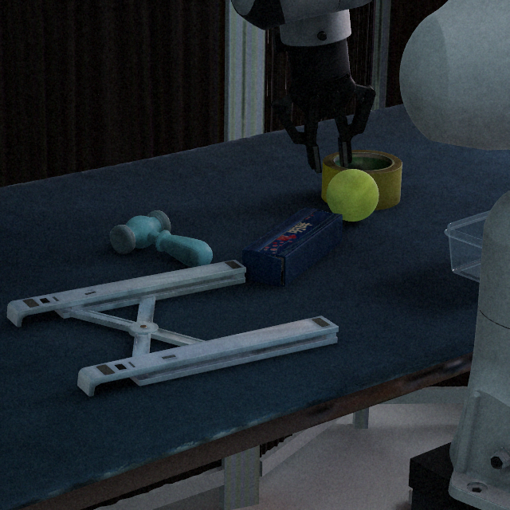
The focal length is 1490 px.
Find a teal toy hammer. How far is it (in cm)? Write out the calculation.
Location: (152, 227)
Edges: (113, 227), (207, 245)
Apparent size = √((207 - 113)² + (245 - 227)²) = 96 px
Physical size ≈ 11.5 cm
Distance = focal length × physical size / apparent size = 1490 × 11.5 / 96 = 178.5 cm
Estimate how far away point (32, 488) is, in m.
1.225
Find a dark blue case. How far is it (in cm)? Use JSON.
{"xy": [322, 233], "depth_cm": 171.4}
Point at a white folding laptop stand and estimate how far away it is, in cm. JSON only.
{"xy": [132, 293], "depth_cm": 158.1}
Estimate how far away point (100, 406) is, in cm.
136.6
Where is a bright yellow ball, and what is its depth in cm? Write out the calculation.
Location: (347, 198)
Edges: (352, 168), (352, 221)
Apparent size = 221 - 168 = 53 px
Physical size ≈ 6.4 cm
Distance = focal length × physical size / apparent size = 1490 × 6.4 / 53 = 179.9 cm
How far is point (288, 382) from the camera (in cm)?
141.9
